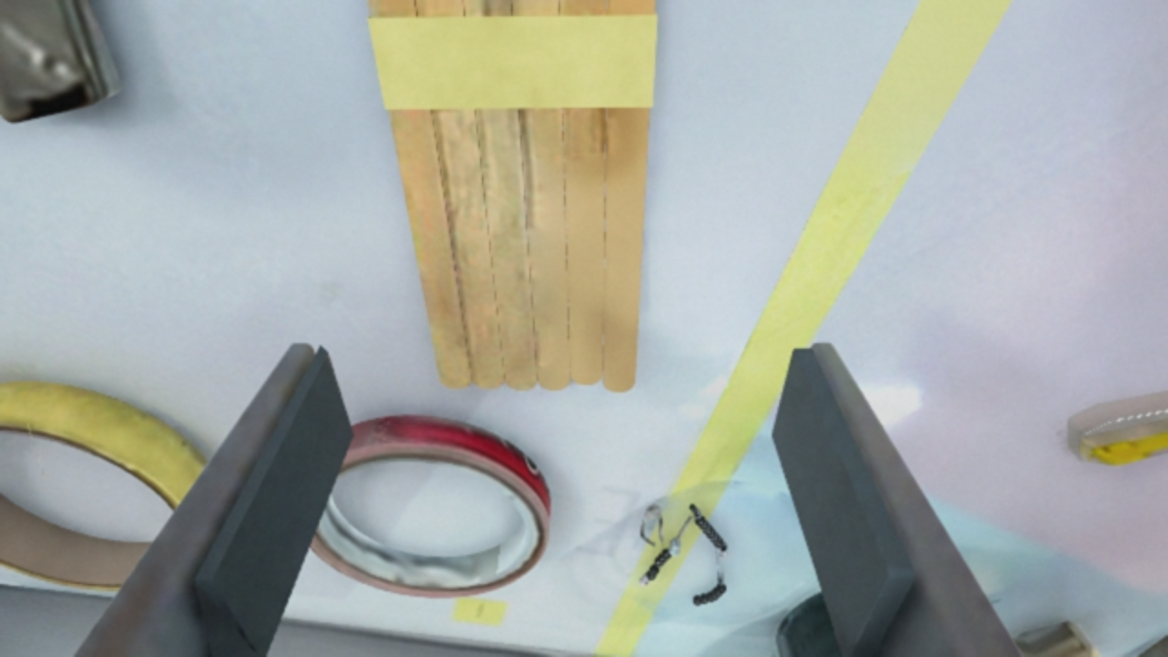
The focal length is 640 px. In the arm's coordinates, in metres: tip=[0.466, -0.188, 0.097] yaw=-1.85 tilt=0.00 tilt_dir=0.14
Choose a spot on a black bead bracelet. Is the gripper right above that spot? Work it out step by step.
Black bead bracelet: at (716, 537)
Going straight down, the gripper lands at: (569, 238)
Error right in the picture ≈ 0.051 m
Error up in the picture ≈ -0.122 m
Picture right, in the arm's axes = (cos(yaw), sin(yaw)) = (cos(-1.85), sin(-1.85)) = (-0.276, -0.961)
Picture up, in the arm's axes = (-sin(yaw), cos(yaw)) = (0.961, -0.276)
Move = error right * picture right + error up * picture up = 0.051 * (-0.276, -0.961) + (-0.122) * (0.961, -0.276) = (-0.131, -0.015) m
Target = tip + move = (0.466, -0.188) + (-0.131, -0.015) = (0.335, -0.203) m
Distance to move = sqrt((-0.131)^2 + (-0.015)^2) = 0.132 m
Lined up (within 0.02 m)? 0.132 >= 0.02, so no
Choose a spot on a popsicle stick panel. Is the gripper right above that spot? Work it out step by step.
Popsicle stick panel: at (444, 79)
Going straight down, the gripper lands at: (569, 238)
Error right in the picture ≈ -0.027 m
Error up in the picture ≈ 0.039 m
Picture right, in the arm's axes = (cos(yaw), sin(yaw)) = (cos(-1.85), sin(-1.85)) = (-0.276, -0.961)
Picture up, in the arm's axes = (-sin(yaw), cos(yaw)) = (0.961, -0.276)
Move = error right * picture right + error up * picture up = -0.027 * (-0.276, -0.961) + 0.039 * (0.961, -0.276) = (0.045, 0.015) m
Target = tip + move = (0.466, -0.188) + (0.045, 0.015) = (0.511, -0.173) m
Distance to move = sqrt(0.045^2 + 0.015^2) = 0.047 m
Lined up (within 0.02 m)? 0.047 >= 0.02, so no
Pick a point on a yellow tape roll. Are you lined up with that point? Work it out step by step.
Yellow tape roll: at (145, 444)
Going straight down, the gripper lands at: (569, 238)
Error right in the picture ≈ -0.130 m
Error up in the picture ≈ -0.065 m
Picture right, in the arm's axes = (cos(yaw), sin(yaw)) = (cos(-1.85), sin(-1.85)) = (-0.276, -0.961)
Picture up, in the arm's axes = (-sin(yaw), cos(yaw)) = (0.961, -0.276)
Move = error right * picture right + error up * picture up = -0.130 * (-0.276, -0.961) + (-0.065) * (0.961, -0.276) = (-0.027, 0.143) m
Target = tip + move = (0.466, -0.188) + (-0.027, 0.143) = (0.439, -0.045) m
Distance to move = sqrt((-0.027)^2 + 0.143^2) = 0.146 m
Lined up (within 0.02 m)? 0.146 >= 0.02, so no
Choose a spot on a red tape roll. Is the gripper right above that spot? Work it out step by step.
Red tape roll: at (446, 444)
Going straight down, the gripper lands at: (569, 238)
Error right in the picture ≈ -0.039 m
Error up in the picture ≈ -0.064 m
Picture right, in the arm's axes = (cos(yaw), sin(yaw)) = (cos(-1.85), sin(-1.85)) = (-0.276, -0.961)
Picture up, in the arm's axes = (-sin(yaw), cos(yaw)) = (0.961, -0.276)
Move = error right * picture right + error up * picture up = -0.039 * (-0.276, -0.961) + (-0.064) * (0.961, -0.276) = (-0.051, 0.055) m
Target = tip + move = (0.466, -0.188) + (-0.051, 0.055) = (0.415, -0.133) m
Distance to move = sqrt((-0.051)^2 + 0.055^2) = 0.075 m
Lined up (within 0.02 m)? 0.075 >= 0.02, so no
